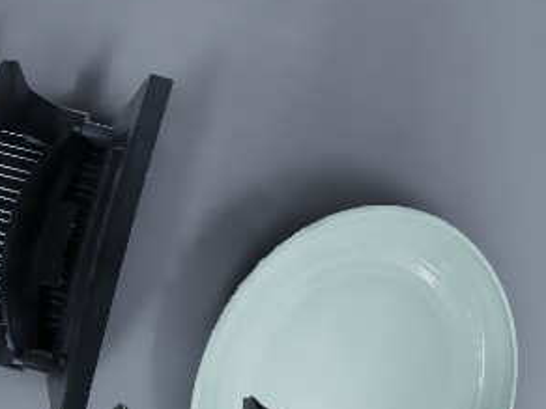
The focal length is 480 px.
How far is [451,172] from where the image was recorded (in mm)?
287

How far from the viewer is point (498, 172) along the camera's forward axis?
0.997 feet

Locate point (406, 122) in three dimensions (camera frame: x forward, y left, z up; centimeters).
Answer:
(27.8, -7.9, 4.9)

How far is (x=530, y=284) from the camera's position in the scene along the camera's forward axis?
0.307 meters

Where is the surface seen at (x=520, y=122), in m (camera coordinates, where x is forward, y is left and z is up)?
(0.320, -0.180, 0.063)

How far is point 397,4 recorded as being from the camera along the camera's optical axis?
0.289 m

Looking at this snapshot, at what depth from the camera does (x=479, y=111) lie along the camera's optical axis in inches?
11.97

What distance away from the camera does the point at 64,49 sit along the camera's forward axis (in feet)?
0.694

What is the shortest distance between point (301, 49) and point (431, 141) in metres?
0.094

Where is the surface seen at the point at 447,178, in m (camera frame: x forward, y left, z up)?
(0.285, -0.107, 0.018)

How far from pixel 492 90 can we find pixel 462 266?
0.133m

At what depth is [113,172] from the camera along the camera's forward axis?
177 millimetres

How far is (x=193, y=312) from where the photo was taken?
0.720ft

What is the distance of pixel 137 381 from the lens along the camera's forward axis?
0.675 feet

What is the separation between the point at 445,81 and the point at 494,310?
0.471ft
